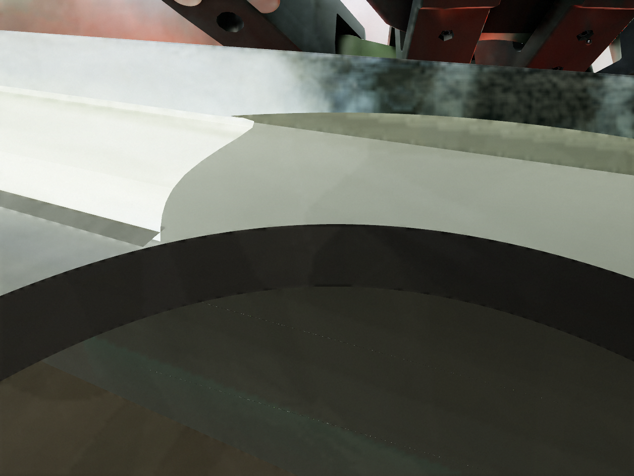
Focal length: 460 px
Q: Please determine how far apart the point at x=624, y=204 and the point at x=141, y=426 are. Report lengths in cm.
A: 5.5 centimetres or so.
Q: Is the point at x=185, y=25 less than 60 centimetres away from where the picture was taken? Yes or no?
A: yes
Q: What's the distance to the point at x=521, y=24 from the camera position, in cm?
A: Maybe 8.5 centimetres.
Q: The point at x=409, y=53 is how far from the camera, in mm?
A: The camera is 83 millimetres from the point at x=409, y=53.
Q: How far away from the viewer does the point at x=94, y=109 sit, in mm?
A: 20 millimetres or so.
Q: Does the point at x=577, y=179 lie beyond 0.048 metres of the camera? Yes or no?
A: no
